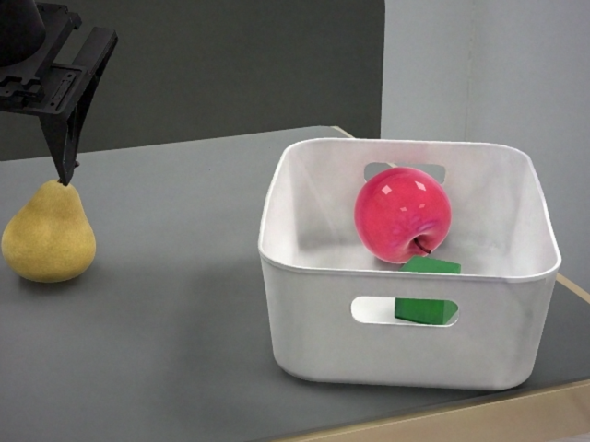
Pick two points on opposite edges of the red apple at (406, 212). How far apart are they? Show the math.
Actual size ≈ 8.1 cm
Endpoints: (356, 230), (448, 198)
Apparent size = sqrt((448 - 356)^2 + (230 - 198)^2) = 97 px
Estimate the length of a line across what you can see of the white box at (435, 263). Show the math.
Actual size ≈ 21.1 cm
Endpoints: (260, 255), (557, 270)
Apparent size = sqrt((557 - 260)^2 + (270 - 255)^2) = 297 px
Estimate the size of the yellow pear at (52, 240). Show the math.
Actual size ≈ 7.4 cm
Endpoints: (20, 276), (82, 207)
Apparent size = sqrt((82 - 20)^2 + (276 - 207)^2) = 93 px
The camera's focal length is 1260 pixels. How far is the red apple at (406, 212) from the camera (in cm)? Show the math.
Depth = focal length * actual size / apparent size = 1260 * 8.1 / 97 = 105.2 cm
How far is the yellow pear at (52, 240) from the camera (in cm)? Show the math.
Depth = focal length * actual size / apparent size = 1260 * 7.4 / 93 = 100.3 cm
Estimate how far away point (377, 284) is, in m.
0.839
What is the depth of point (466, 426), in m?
0.871
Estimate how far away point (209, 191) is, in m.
1.238
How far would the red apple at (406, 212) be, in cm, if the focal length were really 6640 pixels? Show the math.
Depth = focal length * actual size / apparent size = 6640 * 8.1 / 97 = 554.5 cm
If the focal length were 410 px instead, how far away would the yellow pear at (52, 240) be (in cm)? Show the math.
Depth = focal length * actual size / apparent size = 410 * 7.4 / 93 = 32.6 cm
